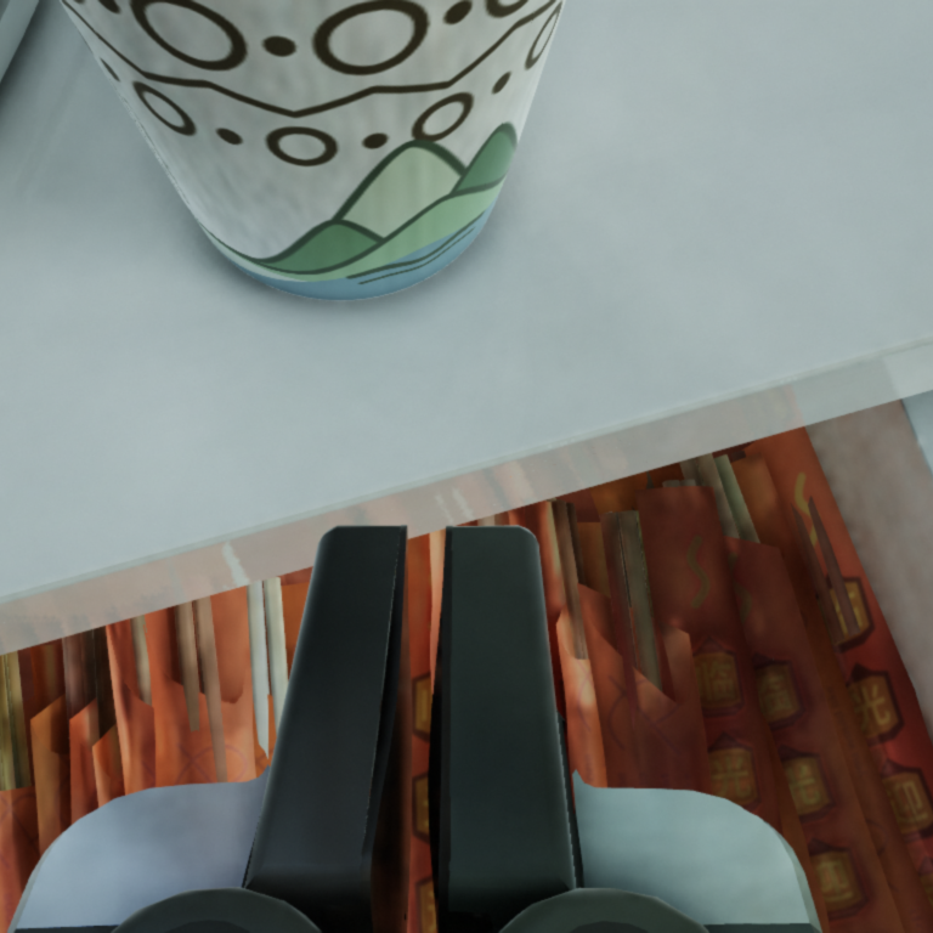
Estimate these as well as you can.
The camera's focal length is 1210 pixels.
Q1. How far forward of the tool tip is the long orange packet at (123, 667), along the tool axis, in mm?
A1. 171 millimetres

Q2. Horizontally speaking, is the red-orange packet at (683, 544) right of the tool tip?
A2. yes

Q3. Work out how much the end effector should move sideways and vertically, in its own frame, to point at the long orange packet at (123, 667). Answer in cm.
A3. left 8.6 centimetres and down 13.8 centimetres

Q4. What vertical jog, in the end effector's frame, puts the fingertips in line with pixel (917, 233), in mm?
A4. down 10 millimetres

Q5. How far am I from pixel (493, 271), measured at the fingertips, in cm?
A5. 12.8 centimetres

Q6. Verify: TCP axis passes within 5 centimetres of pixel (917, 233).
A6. no

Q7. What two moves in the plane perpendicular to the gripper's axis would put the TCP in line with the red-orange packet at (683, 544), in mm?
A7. right 63 millimetres and down 121 millimetres

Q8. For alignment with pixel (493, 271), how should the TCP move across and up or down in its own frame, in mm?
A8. right 8 millimetres and down 15 millimetres

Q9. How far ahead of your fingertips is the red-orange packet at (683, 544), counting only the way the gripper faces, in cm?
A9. 20.3 centimetres

